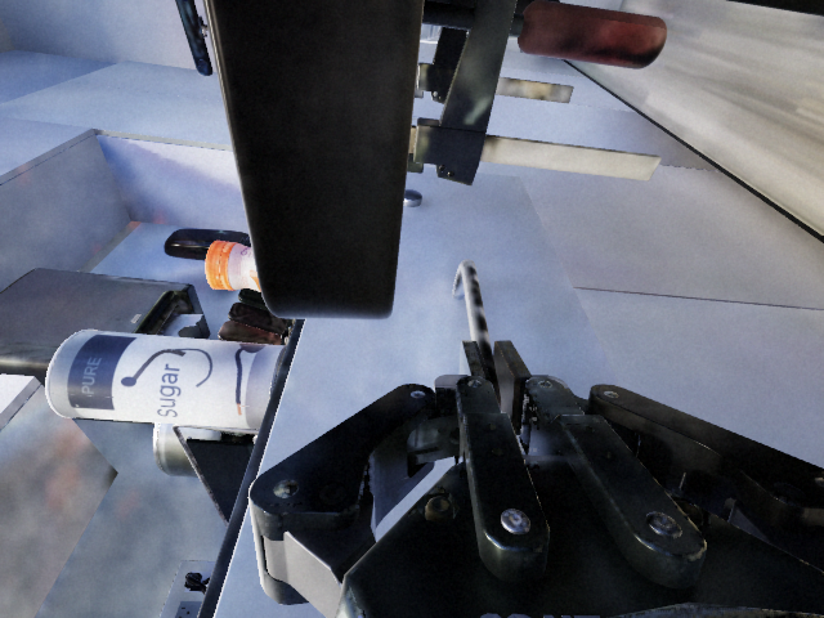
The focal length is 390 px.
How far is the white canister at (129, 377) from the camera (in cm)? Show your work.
Actual span ≈ 17.4 cm
Opposite edges: (51, 371), (272, 388)
Span in the image = sqrt((272 - 51)^2 + (388 - 371)^2) = 222 px
Distance from the camera = focal length * actual span / span in the image = 390 * 17.4 / 222 = 30.6 cm
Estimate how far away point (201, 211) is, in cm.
150.6
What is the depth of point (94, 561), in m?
0.722
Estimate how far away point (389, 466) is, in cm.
10.1
